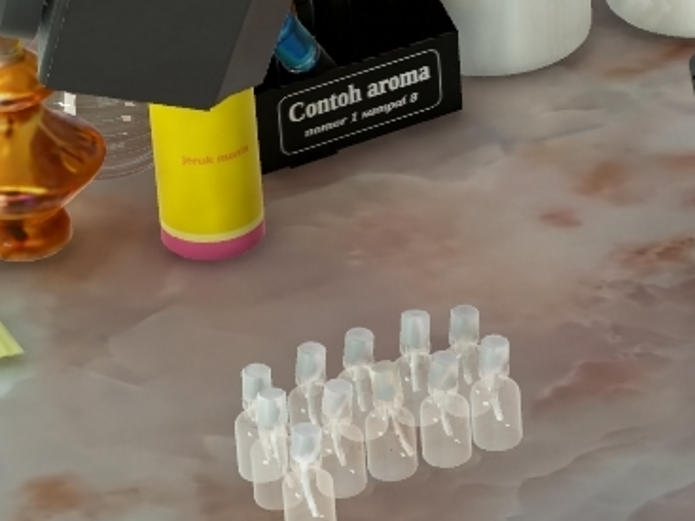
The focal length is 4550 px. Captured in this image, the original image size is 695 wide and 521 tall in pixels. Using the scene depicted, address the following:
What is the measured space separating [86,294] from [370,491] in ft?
0.70

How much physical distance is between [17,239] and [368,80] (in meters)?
0.19

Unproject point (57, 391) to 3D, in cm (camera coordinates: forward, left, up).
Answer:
(196.6, 12.5, -5.6)

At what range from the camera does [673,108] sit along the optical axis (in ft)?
7.06

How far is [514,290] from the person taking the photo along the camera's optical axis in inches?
79.31

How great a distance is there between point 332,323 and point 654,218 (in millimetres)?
165

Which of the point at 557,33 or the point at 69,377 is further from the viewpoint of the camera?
the point at 557,33

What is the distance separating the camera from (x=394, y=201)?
2090 mm

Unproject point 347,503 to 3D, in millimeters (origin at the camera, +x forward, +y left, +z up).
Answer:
(1875, 0, -100)

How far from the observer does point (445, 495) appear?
1875 millimetres

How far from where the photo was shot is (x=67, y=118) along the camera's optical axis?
2.06 m

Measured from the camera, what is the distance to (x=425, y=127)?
2.15 metres

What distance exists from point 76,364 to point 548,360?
0.20 m

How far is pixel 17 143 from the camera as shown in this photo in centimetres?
203.3

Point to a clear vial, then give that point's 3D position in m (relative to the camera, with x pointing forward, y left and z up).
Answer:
(498, 402), at (1.888, -0.063, -0.059)

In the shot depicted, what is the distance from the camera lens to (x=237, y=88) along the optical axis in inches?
66.08

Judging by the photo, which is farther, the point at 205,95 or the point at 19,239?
the point at 19,239

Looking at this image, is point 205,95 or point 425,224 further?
point 425,224
